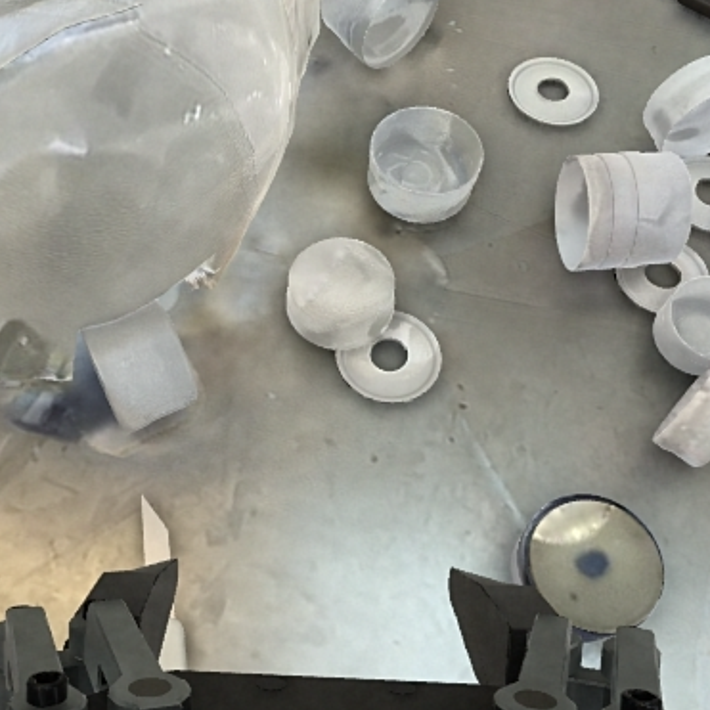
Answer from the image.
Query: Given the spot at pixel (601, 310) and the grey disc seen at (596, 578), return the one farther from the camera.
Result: the spot at pixel (601, 310)
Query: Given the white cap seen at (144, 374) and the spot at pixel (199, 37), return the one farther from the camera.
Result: the white cap seen at (144, 374)
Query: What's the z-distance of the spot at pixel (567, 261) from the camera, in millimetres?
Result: ~484 mm
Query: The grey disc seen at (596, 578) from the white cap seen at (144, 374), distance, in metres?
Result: ~0.213 m
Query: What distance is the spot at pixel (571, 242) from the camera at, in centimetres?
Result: ~49.4 cm
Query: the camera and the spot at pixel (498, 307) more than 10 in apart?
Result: yes
